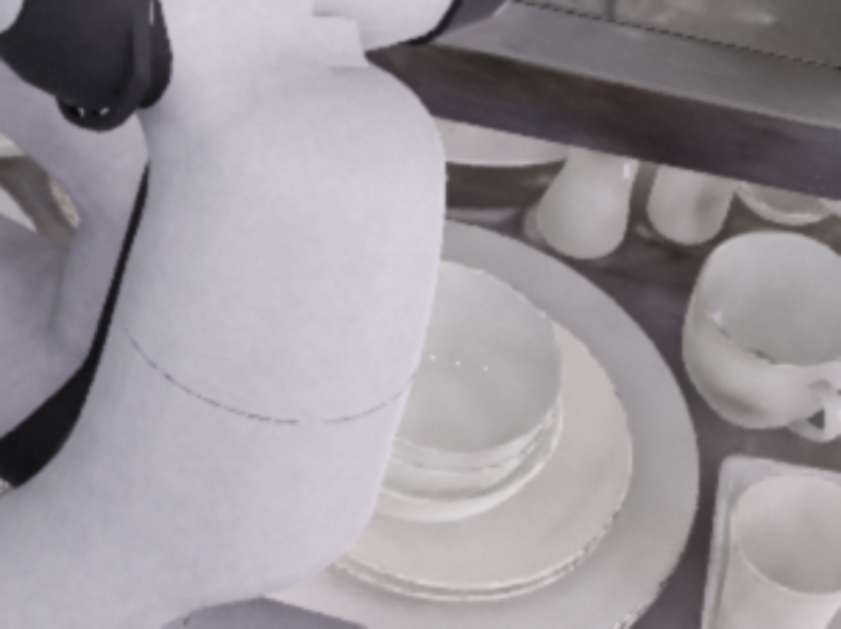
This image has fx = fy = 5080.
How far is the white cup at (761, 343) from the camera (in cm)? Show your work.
Physical size ~ 9.7 cm
Edge pixels: (761, 231), (761, 427)
Apparent size = 427 - 231 = 196 px
Depth = focal length * physical size / apparent size = 5080 * 9.7 / 196 = 251.4 cm
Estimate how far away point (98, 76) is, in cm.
175.4
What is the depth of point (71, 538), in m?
1.85
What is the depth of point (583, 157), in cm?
253.6
